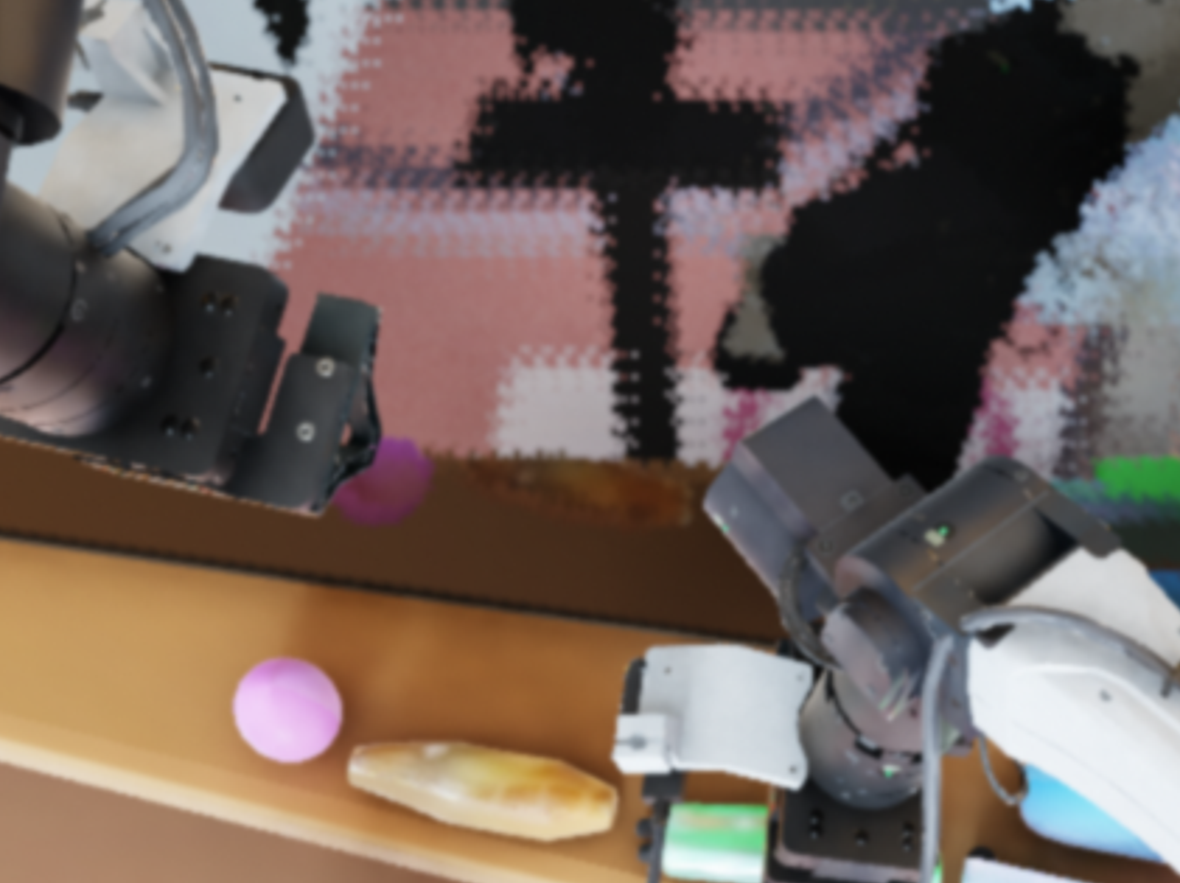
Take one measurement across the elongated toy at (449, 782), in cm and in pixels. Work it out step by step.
Real span ≈ 12.9 cm
Edges: (350, 764), (616, 812)
Span in pixels = √((616 - 350)² + (812 - 764)²) = 270 px
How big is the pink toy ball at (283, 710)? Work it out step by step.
Real span ≈ 4.9 cm
Edges: (236, 710), (341, 710)
Span in pixels = 341 - 236 = 105 px
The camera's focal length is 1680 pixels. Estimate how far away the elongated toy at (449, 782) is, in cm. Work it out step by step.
Depth = focal length × real span / span in pixels = 1680 × 12.9 / 270 = 80.3 cm
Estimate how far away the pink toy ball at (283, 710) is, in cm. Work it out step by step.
Depth = focal length × real span / span in pixels = 1680 × 4.9 / 105 = 78.4 cm
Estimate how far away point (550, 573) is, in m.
0.827
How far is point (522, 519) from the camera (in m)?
0.795
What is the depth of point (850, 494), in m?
0.612
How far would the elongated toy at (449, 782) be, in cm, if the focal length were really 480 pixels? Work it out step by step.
Depth = focal length × real span / span in pixels = 480 × 12.9 / 270 = 22.9 cm
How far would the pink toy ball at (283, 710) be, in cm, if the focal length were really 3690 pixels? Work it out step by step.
Depth = focal length × real span / span in pixels = 3690 × 4.9 / 105 = 172.2 cm
